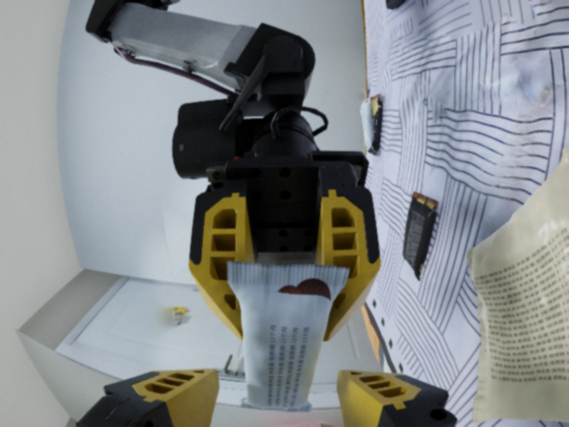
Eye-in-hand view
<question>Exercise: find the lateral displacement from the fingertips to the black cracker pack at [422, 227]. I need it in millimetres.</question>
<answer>175 to the right</answer>
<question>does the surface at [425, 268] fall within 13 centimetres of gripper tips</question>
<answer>No</answer>
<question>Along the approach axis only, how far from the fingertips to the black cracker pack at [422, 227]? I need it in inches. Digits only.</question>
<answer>6.5</answer>
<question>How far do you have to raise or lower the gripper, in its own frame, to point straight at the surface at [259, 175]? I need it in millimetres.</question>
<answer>113 up</answer>
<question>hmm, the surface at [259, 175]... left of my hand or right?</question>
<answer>left</answer>
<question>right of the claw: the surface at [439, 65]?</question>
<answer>Yes</answer>
